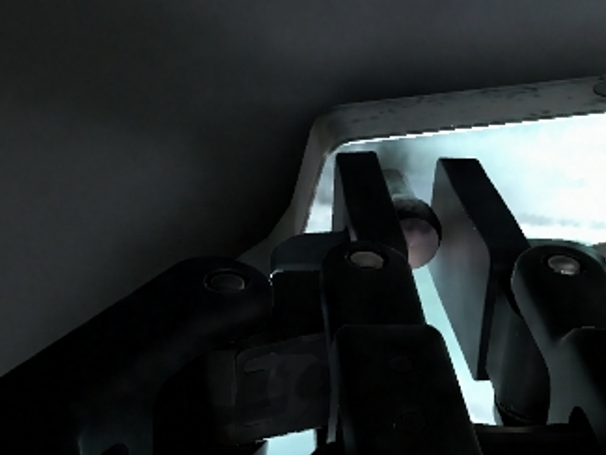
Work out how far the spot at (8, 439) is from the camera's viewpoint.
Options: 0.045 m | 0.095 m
0.095 m
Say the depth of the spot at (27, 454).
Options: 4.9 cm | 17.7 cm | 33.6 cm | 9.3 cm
9.3 cm
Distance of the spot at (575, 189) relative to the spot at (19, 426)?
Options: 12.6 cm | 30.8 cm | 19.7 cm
12.6 cm
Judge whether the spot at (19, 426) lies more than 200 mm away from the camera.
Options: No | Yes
No
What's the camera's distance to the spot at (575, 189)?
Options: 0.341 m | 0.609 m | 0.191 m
0.191 m
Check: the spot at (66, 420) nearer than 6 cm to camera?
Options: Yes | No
No
